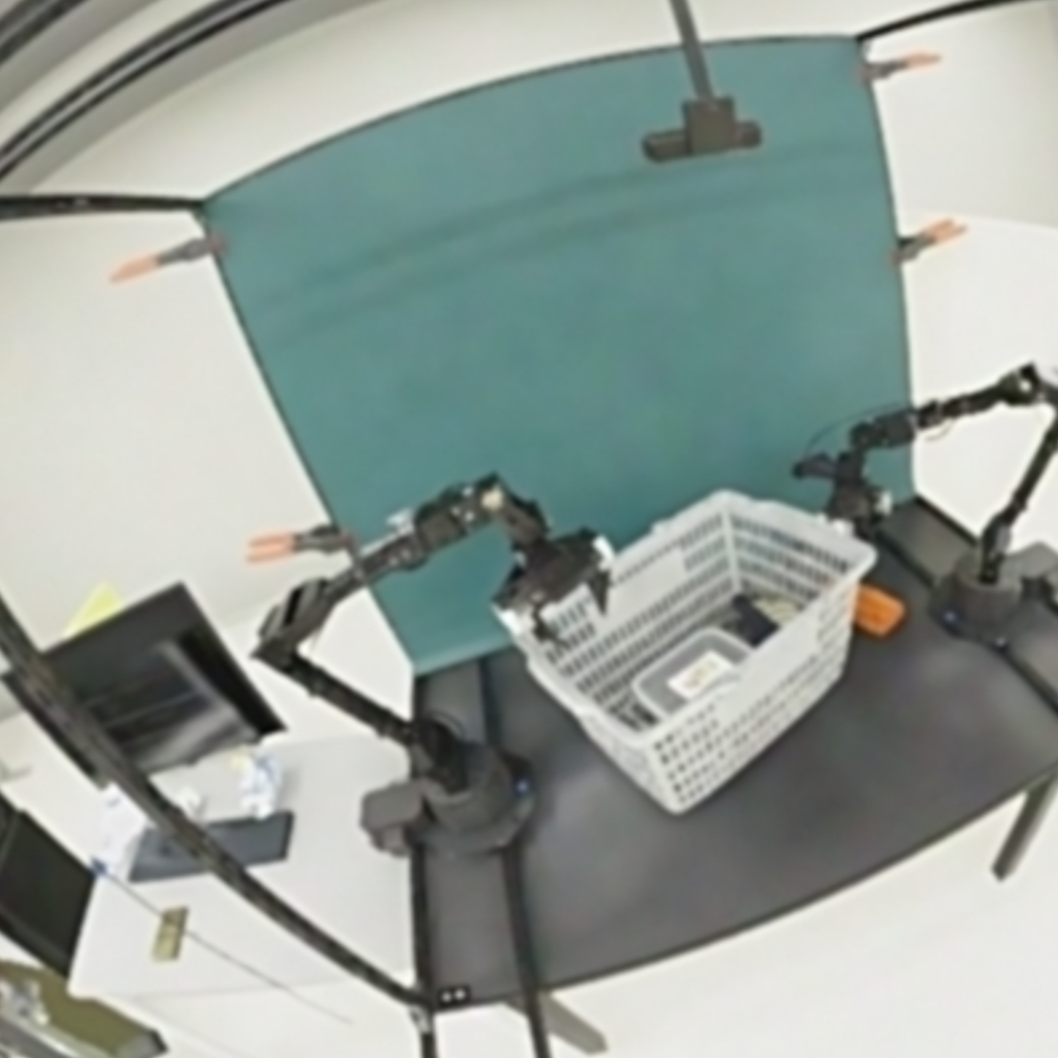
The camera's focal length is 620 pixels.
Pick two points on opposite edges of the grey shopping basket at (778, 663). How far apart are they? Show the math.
Real span ≈ 46.3 cm
Opposite edges: (587, 729), (827, 526)
Span in the image = √((827 - 587)² + (729 - 526)²) = 314 px
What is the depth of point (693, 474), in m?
1.176
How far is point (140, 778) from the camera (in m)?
0.368
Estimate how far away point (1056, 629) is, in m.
0.894
